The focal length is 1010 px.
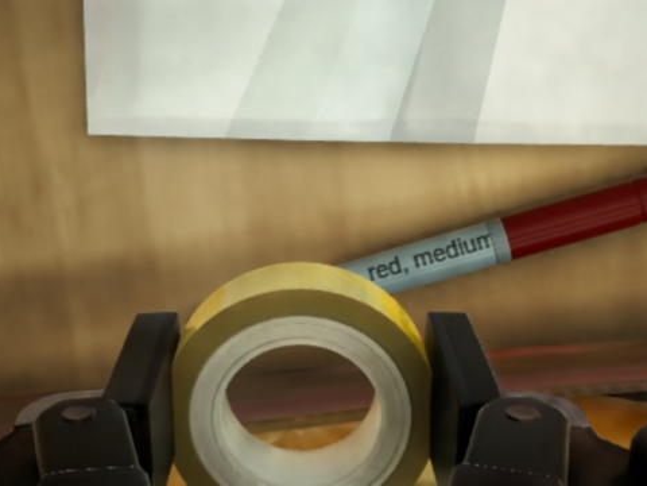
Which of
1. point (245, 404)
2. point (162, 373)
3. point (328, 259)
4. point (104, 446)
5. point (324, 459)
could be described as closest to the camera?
point (104, 446)

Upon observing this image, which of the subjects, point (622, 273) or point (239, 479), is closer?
point (239, 479)

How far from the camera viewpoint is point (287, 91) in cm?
25.8

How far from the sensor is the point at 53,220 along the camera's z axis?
272mm

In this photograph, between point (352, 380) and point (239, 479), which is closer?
point (239, 479)

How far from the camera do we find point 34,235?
0.895ft

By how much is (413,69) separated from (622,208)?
6.5 centimetres

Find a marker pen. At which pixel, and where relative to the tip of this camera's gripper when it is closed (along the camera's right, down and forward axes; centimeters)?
[410,259], offset (2.7, -1.6, 8.8)

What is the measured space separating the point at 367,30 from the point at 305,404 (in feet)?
0.310

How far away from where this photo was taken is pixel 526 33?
0.256m

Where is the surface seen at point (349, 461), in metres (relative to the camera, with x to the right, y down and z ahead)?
(0.004, 0.037, 0.172)

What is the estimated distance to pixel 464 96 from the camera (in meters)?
0.260

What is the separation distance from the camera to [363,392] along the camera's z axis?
0.831ft

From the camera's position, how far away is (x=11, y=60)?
0.259 metres

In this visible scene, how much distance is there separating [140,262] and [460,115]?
0.095 metres

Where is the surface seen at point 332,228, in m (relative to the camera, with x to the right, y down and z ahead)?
(0.002, -0.004, 0.274)

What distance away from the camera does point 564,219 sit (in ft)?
0.862

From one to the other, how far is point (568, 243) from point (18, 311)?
0.495 feet
